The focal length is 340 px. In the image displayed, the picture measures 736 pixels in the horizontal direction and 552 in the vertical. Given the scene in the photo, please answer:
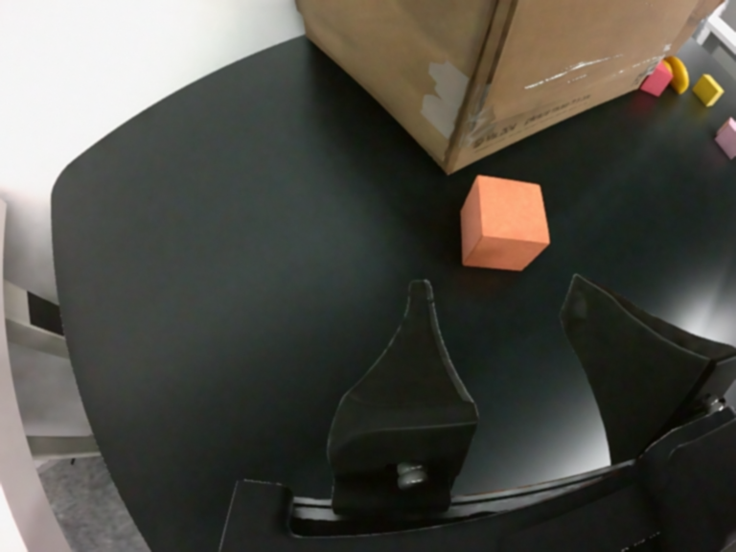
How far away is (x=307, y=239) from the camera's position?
0.183 metres

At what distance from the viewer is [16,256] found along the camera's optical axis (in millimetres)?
228

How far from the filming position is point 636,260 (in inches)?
7.16

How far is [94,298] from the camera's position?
0.168 m

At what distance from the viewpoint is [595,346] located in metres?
0.097

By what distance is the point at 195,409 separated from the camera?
0.489 ft

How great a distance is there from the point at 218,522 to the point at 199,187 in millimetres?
196

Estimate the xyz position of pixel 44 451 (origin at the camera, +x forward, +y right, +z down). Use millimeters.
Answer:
(433, -712, 387)

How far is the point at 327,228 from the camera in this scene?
18.5cm

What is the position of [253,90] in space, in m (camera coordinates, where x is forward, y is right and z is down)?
(0.230, -0.090, -0.146)

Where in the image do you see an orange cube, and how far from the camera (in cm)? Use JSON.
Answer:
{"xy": [517, 232], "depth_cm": 14.6}

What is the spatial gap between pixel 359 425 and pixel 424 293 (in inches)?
2.36

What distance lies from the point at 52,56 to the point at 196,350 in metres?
0.247

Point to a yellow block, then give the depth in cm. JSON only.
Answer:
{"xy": [701, 88], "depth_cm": 27.0}

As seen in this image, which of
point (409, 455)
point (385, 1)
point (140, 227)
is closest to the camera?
point (409, 455)

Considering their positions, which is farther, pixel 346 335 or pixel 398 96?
pixel 398 96

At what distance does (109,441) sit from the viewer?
0.454 feet

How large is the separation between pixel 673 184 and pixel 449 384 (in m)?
0.316

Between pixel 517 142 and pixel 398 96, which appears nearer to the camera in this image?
pixel 398 96
